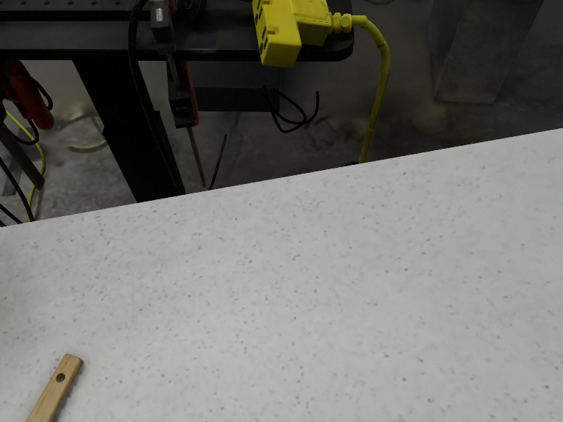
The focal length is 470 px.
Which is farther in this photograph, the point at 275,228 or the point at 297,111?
the point at 297,111

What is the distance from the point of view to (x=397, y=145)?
4.975ft

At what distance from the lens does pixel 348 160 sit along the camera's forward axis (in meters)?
1.49

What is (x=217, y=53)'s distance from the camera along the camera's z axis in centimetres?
47.3

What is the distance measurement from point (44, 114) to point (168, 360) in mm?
463

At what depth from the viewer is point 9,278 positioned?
336 millimetres

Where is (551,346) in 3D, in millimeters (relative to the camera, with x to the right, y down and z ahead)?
(175, 88, 303)

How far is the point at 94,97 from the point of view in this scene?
25.61 inches

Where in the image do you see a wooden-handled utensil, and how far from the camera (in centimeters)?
(56,395), 28.6 centimeters

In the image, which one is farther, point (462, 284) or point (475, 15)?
point (475, 15)

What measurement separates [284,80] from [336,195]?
1.40m

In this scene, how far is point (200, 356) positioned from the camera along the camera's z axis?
304mm

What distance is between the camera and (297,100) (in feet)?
5.36

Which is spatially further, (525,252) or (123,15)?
(123,15)

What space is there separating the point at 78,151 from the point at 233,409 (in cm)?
142.8

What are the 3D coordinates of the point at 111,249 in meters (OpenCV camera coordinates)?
(-0.126, 0.029, 0.347)

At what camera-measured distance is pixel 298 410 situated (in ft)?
0.94

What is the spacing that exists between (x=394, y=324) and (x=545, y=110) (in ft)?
5.15
